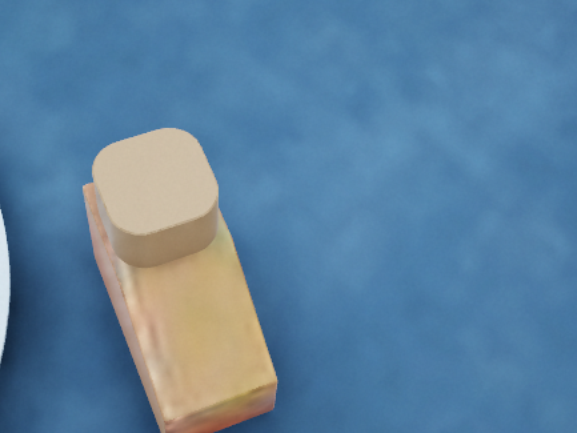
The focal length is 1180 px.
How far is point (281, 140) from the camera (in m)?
0.364
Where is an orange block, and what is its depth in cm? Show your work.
Position in the image: (159, 283)
Edge pixels: (130, 137), (220, 430)
Size in the image = √((220 − 130)² + (430 − 137)²) = 307 px
Real size ≈ 8.0 cm
Distance from the camera = focal length × real size / size in the image = 1180 × 8.0 / 307 = 30.7 cm
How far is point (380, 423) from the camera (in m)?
0.320
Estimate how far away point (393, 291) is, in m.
0.341
